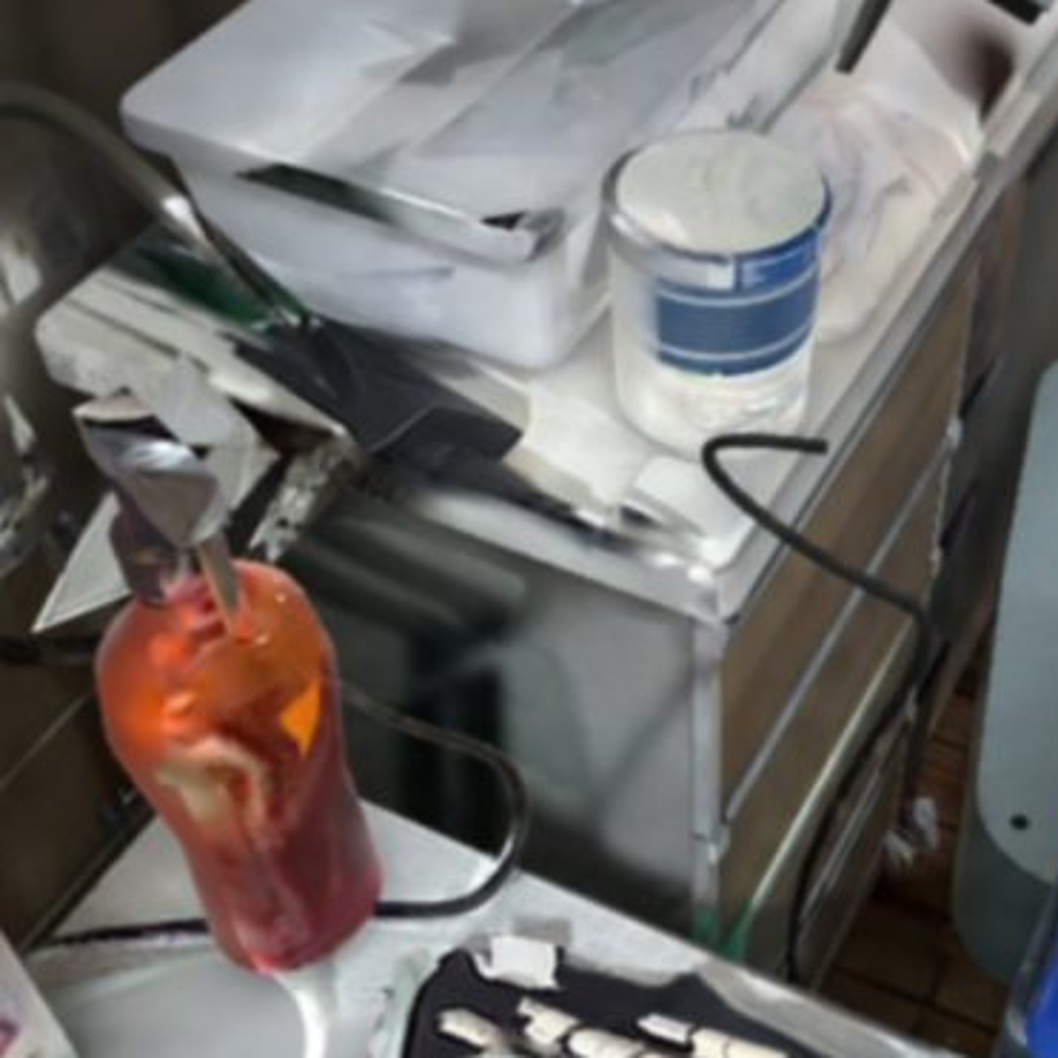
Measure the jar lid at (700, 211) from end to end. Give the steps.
Physical size ≈ 9.2 cm
Edges: (602, 211), (831, 211)
Size in the image = 831 − 602 = 229 px
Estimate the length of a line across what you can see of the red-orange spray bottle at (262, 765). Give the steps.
Physical size ≈ 6.9 cm
Edges: (150, 801), (344, 740)
Size in the image = √((344 − 150)² + (801 − 740)²) = 203 px
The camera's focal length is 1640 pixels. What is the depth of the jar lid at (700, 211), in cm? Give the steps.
Depth = focal length × physical size / size in the image = 1640 × 9.2 / 229 = 65.9 cm
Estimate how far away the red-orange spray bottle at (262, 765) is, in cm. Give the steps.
Depth = focal length × physical size / size in the image = 1640 × 6.9 / 203 = 55.7 cm
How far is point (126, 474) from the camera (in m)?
0.480
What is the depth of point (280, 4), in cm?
79.4
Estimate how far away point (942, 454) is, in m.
1.069
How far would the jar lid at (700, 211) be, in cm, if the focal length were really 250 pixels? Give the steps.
Depth = focal length × physical size / size in the image = 250 × 9.2 / 229 = 10.0 cm
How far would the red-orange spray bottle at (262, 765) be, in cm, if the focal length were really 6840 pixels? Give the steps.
Depth = focal length × physical size / size in the image = 6840 × 6.9 / 203 = 232.5 cm
